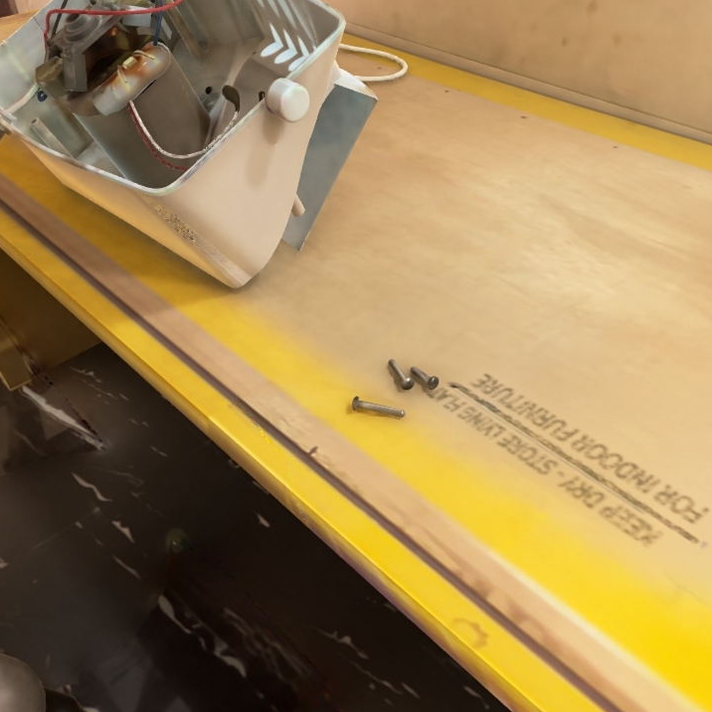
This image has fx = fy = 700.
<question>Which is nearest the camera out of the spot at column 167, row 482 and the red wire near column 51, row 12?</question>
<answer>The red wire near column 51, row 12.</answer>
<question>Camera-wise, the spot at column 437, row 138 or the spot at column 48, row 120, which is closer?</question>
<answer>The spot at column 48, row 120.</answer>
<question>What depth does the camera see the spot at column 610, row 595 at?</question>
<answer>0.270 m.</answer>
